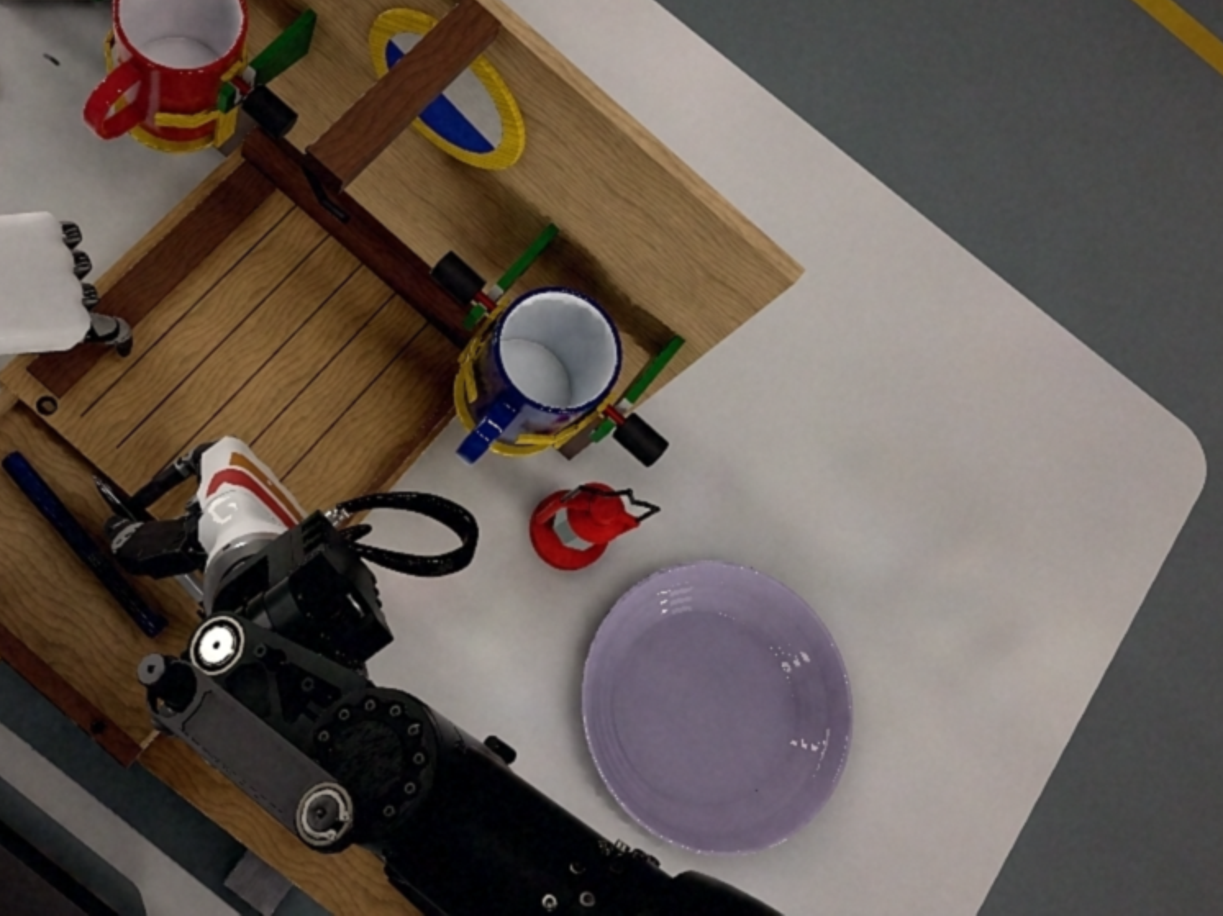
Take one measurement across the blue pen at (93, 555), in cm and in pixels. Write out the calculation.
Real span: about 15.0 cm
Edge pixels: (6, 456), (160, 632)
Apparent span = sqrt((160 - 6)^2 + (632 - 456)^2) = 234 px
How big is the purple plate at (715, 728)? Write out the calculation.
Real span: about 19.7 cm
Edge pixels: (716, 560), (716, 855)
Apparent span = 855 - 560 = 295 px
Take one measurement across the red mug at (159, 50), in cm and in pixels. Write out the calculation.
Real span: about 6.0 cm
Edge pixels: (115, 38), (227, 69)
Apparent span = sqrt((227 - 115)^2 + (69 - 38)^2) = 116 px
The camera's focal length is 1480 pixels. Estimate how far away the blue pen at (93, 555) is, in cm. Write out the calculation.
Distance = focal length * real span / apparent span = 1480 * 15.0 / 234 = 94.9 cm
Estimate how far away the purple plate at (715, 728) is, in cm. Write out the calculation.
Distance = focal length * real span / apparent span = 1480 * 19.7 / 295 = 98.8 cm
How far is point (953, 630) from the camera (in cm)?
110.2
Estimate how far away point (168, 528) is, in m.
0.77
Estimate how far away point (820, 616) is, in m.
1.08
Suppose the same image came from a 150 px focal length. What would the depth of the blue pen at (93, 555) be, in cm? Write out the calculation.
Distance = focal length * real span / apparent span = 150 * 15.0 / 234 = 9.6 cm
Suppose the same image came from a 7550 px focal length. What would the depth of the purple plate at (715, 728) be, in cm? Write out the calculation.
Distance = focal length * real span / apparent span = 7550 * 19.7 / 295 = 504.2 cm
